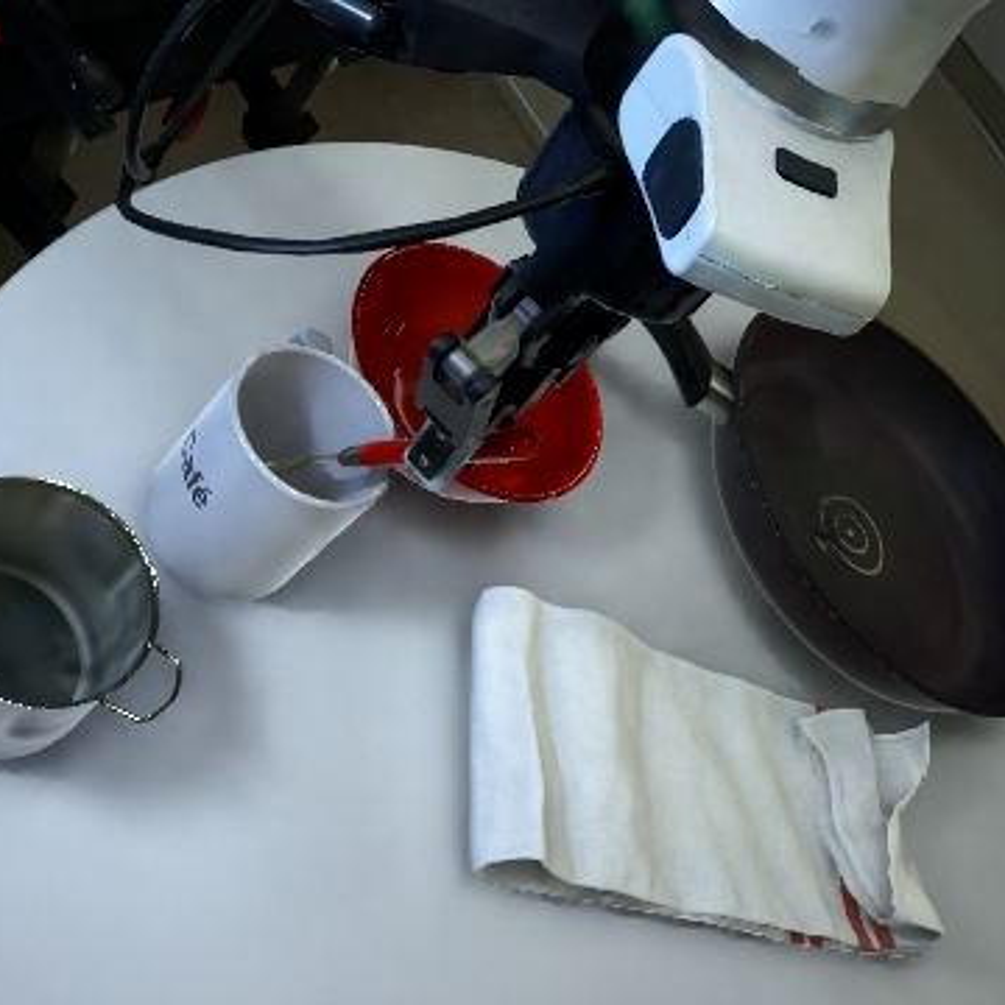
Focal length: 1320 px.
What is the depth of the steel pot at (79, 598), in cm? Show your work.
True span ≈ 10.6 cm
Opposite edges: (26, 478), (26, 753)
Apparent span = 753 - 478 = 275 px
Distance from the camera = focal length · true span / apparent span = 1320 · 10.6 / 275 = 50.9 cm
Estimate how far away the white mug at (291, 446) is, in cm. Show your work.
True span ≈ 12.3 cm
Opposite edges: (164, 562), (365, 380)
Apparent span = √((365 - 164)² + (562 - 380)²) = 271 px
Distance from the camera = focal length · true span / apparent span = 1320 · 12.3 / 271 = 59.9 cm
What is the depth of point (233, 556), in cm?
58.1
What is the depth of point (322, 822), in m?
0.588
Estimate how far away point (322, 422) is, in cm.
61.7
